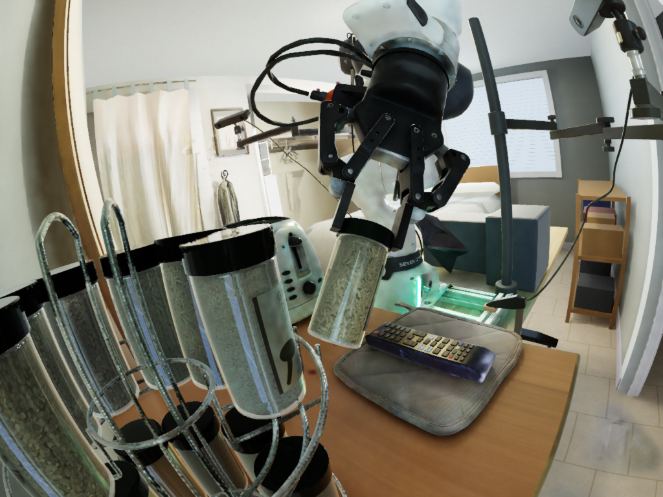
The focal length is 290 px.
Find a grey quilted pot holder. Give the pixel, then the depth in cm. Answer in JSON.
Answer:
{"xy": [370, 371], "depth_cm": 35.1}

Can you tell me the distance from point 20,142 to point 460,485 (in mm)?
601

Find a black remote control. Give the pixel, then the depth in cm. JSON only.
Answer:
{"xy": [458, 362], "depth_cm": 29.6}

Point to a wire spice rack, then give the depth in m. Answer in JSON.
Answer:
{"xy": [40, 252], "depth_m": 0.062}

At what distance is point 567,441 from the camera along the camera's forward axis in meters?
0.771

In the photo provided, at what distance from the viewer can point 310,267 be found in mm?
534

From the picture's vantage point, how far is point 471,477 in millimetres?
182

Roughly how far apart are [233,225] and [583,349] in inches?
77.64

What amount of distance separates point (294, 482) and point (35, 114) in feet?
1.864

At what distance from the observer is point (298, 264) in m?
0.523

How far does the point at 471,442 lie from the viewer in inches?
8.65

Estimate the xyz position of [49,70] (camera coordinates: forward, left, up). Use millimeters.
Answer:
(322, 581, 366)

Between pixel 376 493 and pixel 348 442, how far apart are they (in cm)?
7.0

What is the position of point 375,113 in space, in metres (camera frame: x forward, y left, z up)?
(0.229, -0.037, 0.114)

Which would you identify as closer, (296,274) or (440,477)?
(440,477)

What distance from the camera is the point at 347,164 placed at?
21.9 cm

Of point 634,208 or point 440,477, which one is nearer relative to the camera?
point 440,477

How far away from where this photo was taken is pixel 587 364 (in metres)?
1.129

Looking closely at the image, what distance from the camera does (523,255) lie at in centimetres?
68.8

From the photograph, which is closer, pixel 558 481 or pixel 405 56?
pixel 405 56
